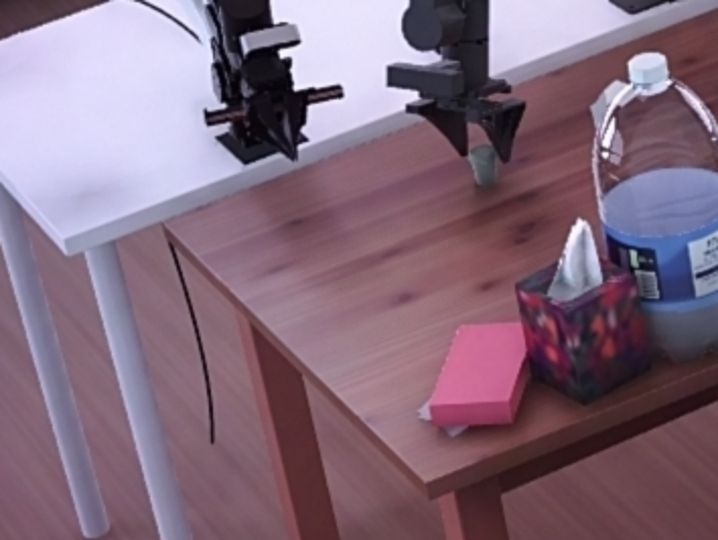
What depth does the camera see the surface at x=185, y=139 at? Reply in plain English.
The estimated depth of the surface at x=185, y=139 from the camera is 3.85 m.
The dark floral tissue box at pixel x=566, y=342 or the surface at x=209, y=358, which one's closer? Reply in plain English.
Comparing how far the surface at x=209, y=358 and the dark floral tissue box at pixel x=566, y=342 are from the camera, the nearer is the dark floral tissue box at pixel x=566, y=342.
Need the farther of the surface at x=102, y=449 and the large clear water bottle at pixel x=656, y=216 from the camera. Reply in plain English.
Of the surface at x=102, y=449 and the large clear water bottle at pixel x=656, y=216, the more distant from the viewpoint is the surface at x=102, y=449.
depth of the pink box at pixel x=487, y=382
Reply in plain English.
Seen from the camera, the pink box at pixel x=487, y=382 lies at a depth of 3.20 m.
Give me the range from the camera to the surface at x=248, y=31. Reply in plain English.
The camera is separated from the surface at x=248, y=31 by 3.58 m.
